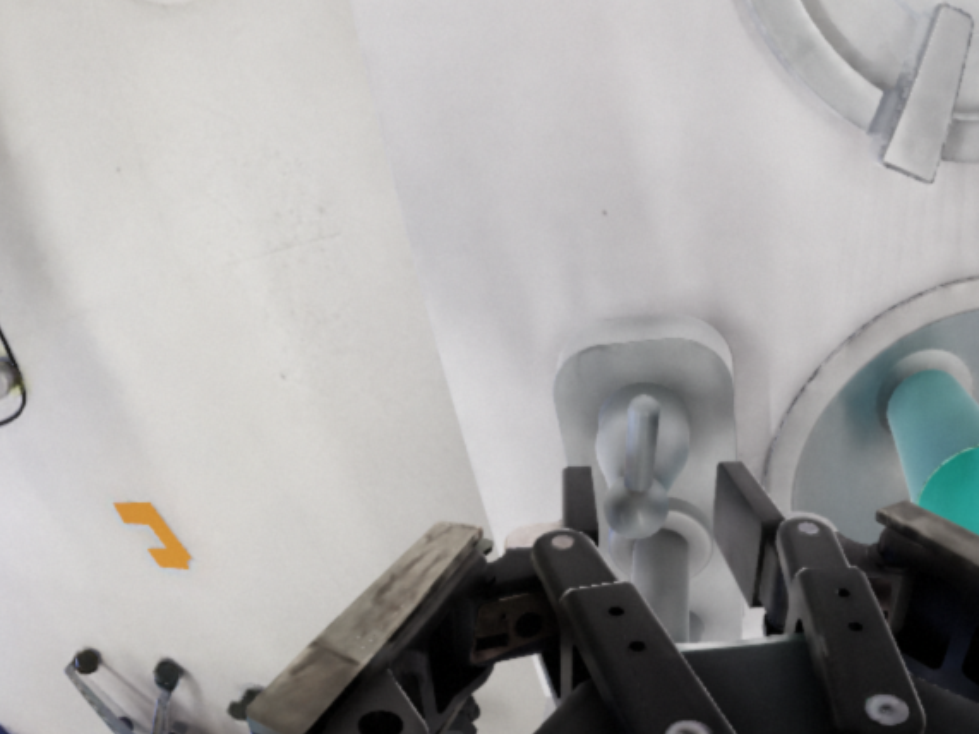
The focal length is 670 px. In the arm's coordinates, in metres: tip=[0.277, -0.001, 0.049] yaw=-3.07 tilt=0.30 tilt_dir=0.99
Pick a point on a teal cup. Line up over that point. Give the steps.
Teal cup: at (930, 426)
Going straight down, the gripper lands at: (658, 409)
Gap right in the image ≈ 0.108 m
Gap up in the image ≈ -0.019 m
Image right, in the arm's axes = (cos(yaw), sin(yaw)) = (cos(-3.07), sin(-3.07)) = (-0.997, -0.072)
Image up, in the arm's axes = (-sin(yaw), cos(yaw)) = (0.072, -0.997)
Move = gap right × image right + gap up × image up = 0.108 × (-0.997, -0.072) + (-0.019) × (0.072, -0.997) = (-0.109, 0.011) m
New position = tip + move = (0.277, -0.001) + (-0.109, 0.011) = (0.168, 0.010) m
Length of the move = √((-0.109)² + 0.011²) = 0.110 m
Lined up before the move (within 0.02 m)? 0.110 ≥ 0.02, so no
